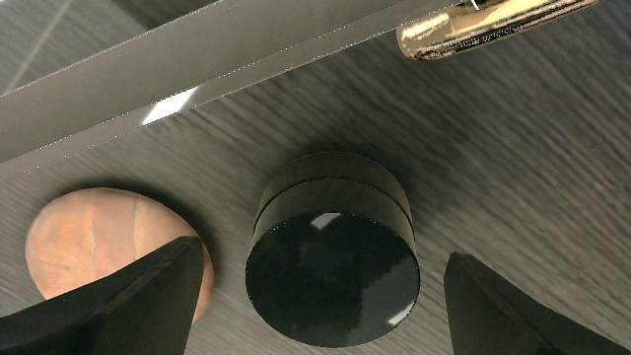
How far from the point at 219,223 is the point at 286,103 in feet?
0.152

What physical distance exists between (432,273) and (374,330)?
0.039m

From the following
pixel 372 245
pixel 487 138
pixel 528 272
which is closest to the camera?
pixel 372 245

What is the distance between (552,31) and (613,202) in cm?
5.7

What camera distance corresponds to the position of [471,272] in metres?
0.126

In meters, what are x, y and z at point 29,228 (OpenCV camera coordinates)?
(-0.089, 0.016, 0.170)

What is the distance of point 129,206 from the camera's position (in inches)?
6.33

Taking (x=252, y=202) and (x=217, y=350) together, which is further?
(x=217, y=350)

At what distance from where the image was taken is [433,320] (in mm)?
187

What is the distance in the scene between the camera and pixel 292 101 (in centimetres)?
15.1

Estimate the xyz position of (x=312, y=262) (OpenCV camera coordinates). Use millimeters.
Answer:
(-1, 21, 136)

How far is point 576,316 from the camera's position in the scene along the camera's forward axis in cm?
18.3

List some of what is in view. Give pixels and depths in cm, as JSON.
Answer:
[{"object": "cosmetic jar", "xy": [379, 175], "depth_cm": 15.0}]

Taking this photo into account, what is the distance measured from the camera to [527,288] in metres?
0.178

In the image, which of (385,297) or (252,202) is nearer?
(385,297)

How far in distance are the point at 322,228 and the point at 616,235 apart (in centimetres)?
9.7

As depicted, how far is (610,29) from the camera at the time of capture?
0.137m

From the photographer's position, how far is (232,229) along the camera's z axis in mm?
173
